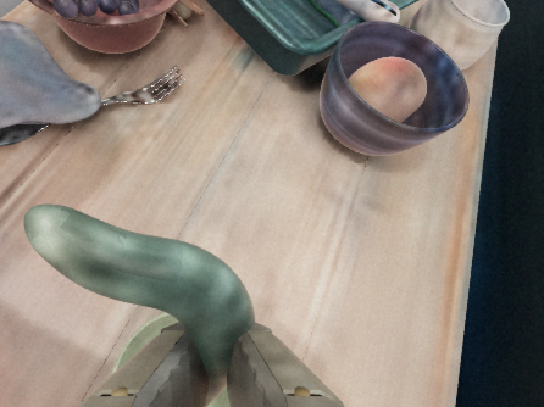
**Question:** Measure how far the grey cloth @ (x=14, y=56) is from the gripper's fingertips.
A: 747 mm B: 175 mm C: 361 mm D: 85 mm
**Answer:** C: 361 mm

**Question:** Tell me how to nudge the arm so it's aiming right at the dark purple bowl @ (x=355, y=49).
A: 145 mm to the left, 161 mm up B: 145 mm to the right, 161 mm up C: 145 mm to the right, 161 mm down D: 145 mm to the left, 161 mm down
**Answer:** B: 145 mm to the right, 161 mm up

**Question:** How much farther forward along the tool axis is the metal utensil @ (x=132, y=96) than the fingertips?
A: 261 mm B: 401 mm
**Answer:** A: 261 mm

**Question:** Determine if the metal utensil @ (x=132, y=96) is positioned left of the end effector.
A: No B: Yes
**Answer:** B: Yes

